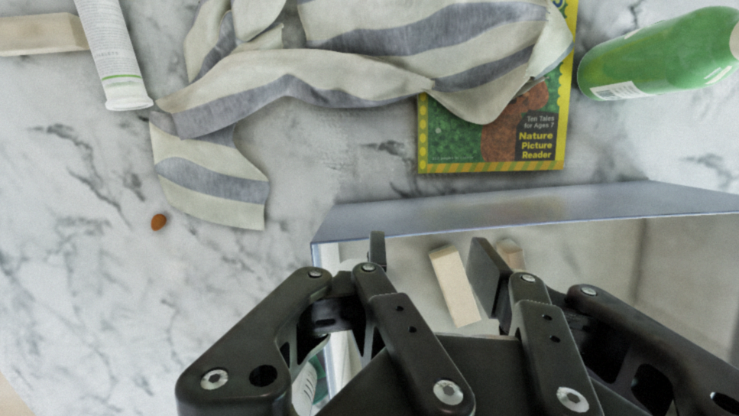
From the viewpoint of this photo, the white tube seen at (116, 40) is 262 millimeters away.
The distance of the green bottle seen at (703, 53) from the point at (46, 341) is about 600 millimeters.
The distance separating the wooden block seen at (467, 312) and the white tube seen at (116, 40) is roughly 372 millimeters.
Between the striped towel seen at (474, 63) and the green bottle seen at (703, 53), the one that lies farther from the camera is the striped towel.
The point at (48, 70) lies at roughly 289 millimeters from the camera.
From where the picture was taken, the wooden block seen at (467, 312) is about 313 millimeters away.
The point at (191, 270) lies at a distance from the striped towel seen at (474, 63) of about 322 millimeters.
